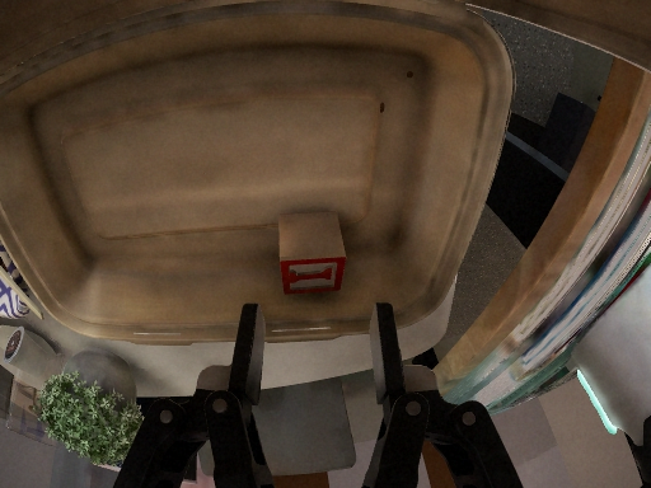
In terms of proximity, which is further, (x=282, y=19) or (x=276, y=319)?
(x=276, y=319)

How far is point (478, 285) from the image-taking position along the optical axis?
1483 mm

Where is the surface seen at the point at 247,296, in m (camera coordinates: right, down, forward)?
(-0.044, 0.030, 0.158)

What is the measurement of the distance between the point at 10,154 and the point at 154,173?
0.290 feet

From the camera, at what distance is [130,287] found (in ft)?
0.495

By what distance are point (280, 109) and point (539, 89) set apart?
46.64 inches

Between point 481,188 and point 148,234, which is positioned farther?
point 148,234

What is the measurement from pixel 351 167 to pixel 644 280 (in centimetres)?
20.4

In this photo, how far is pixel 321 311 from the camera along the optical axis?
156 millimetres

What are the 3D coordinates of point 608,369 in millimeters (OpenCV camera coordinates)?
(202, 89, 123)

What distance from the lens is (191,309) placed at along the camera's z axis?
15.1 centimetres

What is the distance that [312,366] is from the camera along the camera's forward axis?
10.94 inches

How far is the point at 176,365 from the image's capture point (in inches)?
10.04

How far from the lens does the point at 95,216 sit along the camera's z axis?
0.426 ft

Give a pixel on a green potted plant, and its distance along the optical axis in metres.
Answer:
(108,423), 0.174 metres

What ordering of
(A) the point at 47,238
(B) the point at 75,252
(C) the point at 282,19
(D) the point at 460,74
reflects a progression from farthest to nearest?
1. (B) the point at 75,252
2. (A) the point at 47,238
3. (D) the point at 460,74
4. (C) the point at 282,19

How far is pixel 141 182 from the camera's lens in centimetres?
12.4

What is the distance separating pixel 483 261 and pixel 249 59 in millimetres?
1520
